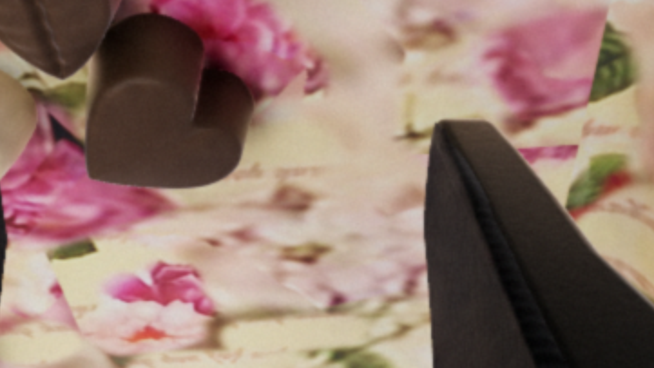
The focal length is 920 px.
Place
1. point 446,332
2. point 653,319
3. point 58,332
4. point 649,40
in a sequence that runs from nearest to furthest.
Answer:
point 653,319 < point 446,332 < point 649,40 < point 58,332

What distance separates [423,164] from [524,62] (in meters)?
0.027

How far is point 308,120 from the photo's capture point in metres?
0.155

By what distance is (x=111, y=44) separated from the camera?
0.136 metres

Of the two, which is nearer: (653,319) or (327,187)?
(653,319)

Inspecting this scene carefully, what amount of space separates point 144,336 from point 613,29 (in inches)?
4.61

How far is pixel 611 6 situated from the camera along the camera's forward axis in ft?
0.459

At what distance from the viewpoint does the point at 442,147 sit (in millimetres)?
74

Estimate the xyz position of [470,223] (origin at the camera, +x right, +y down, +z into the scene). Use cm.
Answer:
(1.0, 0.3, 6.4)

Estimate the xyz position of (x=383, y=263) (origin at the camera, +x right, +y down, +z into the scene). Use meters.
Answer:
(0.011, 0.016, 0.185)

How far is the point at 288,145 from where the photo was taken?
0.522ft

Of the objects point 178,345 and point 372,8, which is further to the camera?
point 178,345

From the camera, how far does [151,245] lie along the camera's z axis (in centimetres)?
17.8

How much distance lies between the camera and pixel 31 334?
0.199m

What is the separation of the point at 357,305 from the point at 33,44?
3.72 inches

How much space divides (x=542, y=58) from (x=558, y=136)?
0.018m

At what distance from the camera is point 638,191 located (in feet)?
0.554
